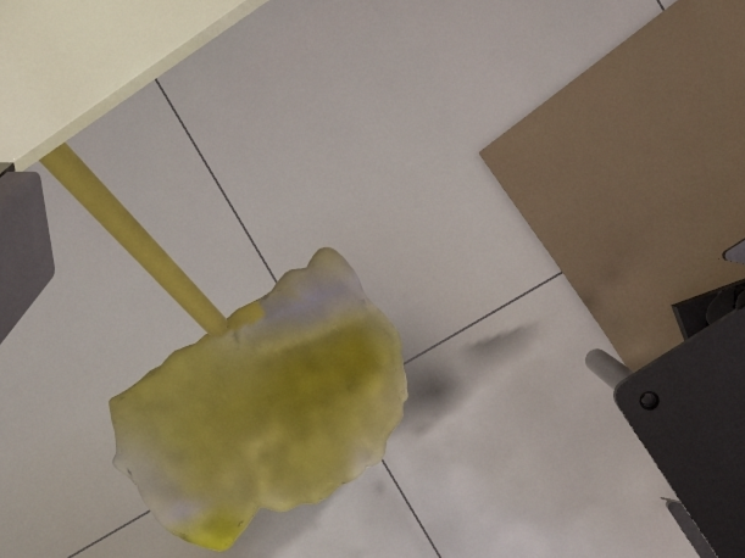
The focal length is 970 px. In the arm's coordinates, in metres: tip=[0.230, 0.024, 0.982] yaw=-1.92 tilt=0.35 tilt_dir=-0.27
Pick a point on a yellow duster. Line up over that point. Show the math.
Yellow duster: at (266, 418)
Going straight down, the gripper lands at: (411, 217)
Gap right in the image ≈ -0.060 m
Gap up in the image ≈ -0.083 m
Image right, in the arm's axes = (cos(yaw), sin(yaw)) = (cos(-1.92), sin(-1.92)) = (-0.342, -0.940)
Image up, in the arm's axes = (-sin(yaw), cos(yaw)) = (0.940, -0.342)
Move = gap right · image right + gap up · image up = -0.060 · (-0.342, -0.940) + (-0.083) · (0.940, -0.342) = (-0.058, 0.085) m
Goal = tip + move = (0.230, 0.024) + (-0.058, 0.085) = (0.172, 0.109) m
Length of the move = √((-0.058)² + 0.085²) = 0.103 m
Lined up before moving (within 0.02 m)? 0.103 ≥ 0.02, so no
